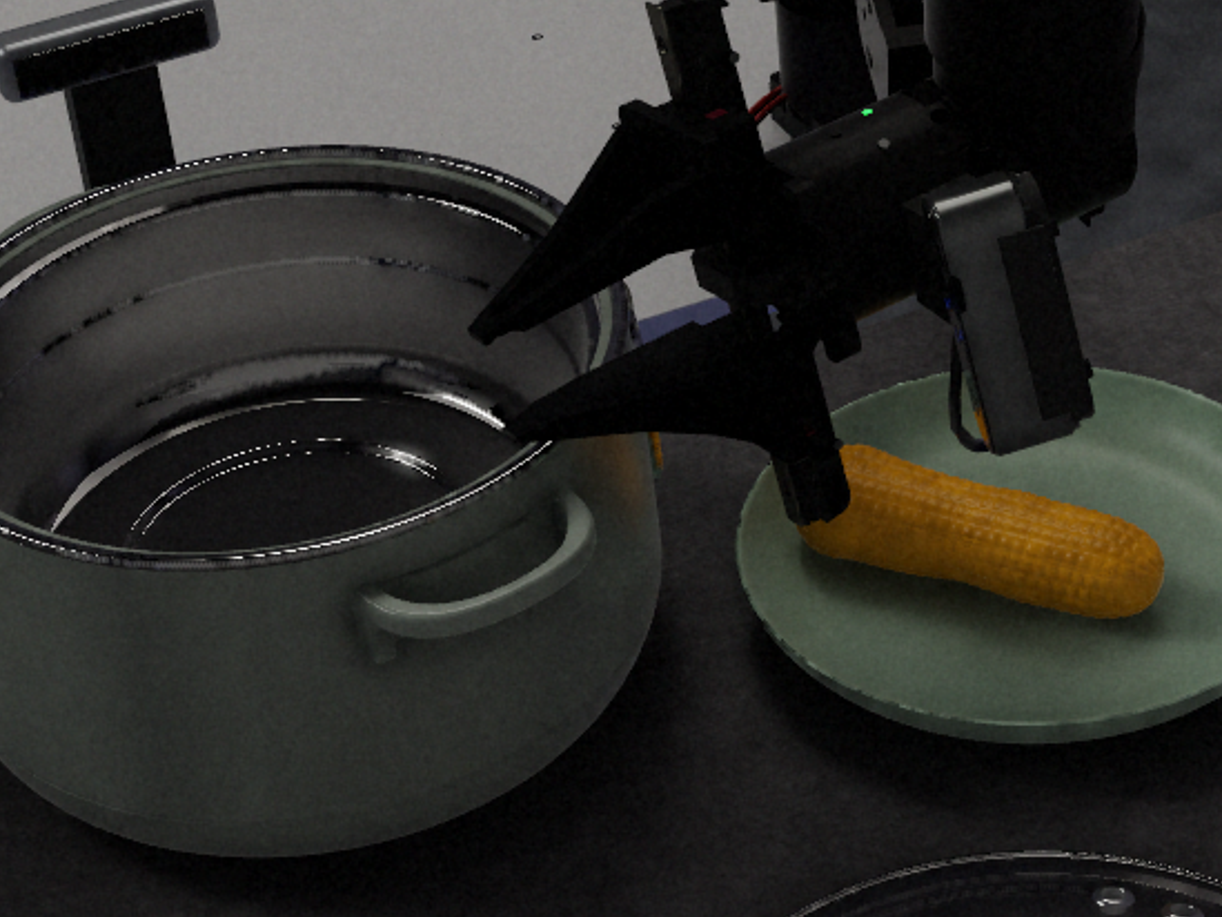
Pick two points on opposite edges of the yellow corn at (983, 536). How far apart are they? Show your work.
Actual span ≈ 3.5 cm
Edges: (970, 584), (998, 487)
Span in the image = √((998 - 970)² + (584 - 487)²) = 101 px
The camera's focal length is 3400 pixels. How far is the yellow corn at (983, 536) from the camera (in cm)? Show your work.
Depth = focal length × actual span / span in the image = 3400 × 3.5 / 101 = 117.8 cm
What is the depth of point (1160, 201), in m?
2.770
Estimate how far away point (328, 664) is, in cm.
102.4
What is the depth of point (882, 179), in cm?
98.5
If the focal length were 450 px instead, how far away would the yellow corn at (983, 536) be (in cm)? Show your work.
Depth = focal length × actual span / span in the image = 450 × 3.5 / 101 = 15.6 cm
